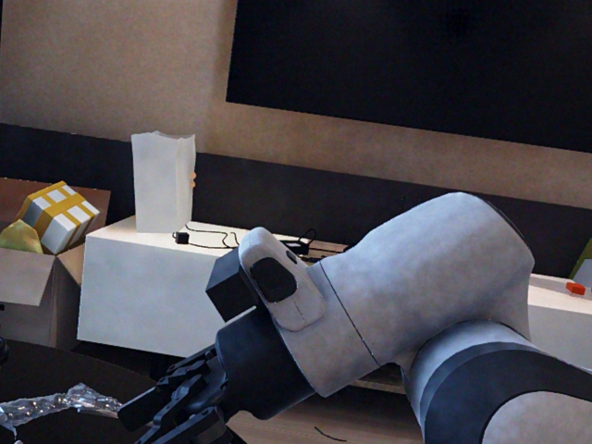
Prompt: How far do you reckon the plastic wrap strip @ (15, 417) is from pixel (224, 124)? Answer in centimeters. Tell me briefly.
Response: Around 156.8 cm, point to point.

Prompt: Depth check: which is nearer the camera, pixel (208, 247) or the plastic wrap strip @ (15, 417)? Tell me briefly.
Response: Going with the plastic wrap strip @ (15, 417).

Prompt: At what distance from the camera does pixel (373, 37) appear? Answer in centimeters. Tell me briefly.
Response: Depth: 189.6 cm.

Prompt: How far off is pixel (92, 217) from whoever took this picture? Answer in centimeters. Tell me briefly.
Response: 185.3 cm.

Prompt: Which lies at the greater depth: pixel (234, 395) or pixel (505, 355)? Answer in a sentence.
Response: Pixel (234, 395) is deeper.

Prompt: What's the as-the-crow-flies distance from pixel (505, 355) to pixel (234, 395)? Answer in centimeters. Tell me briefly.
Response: ~18.2 cm

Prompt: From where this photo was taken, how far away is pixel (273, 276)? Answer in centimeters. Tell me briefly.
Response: Depth: 41.9 cm.

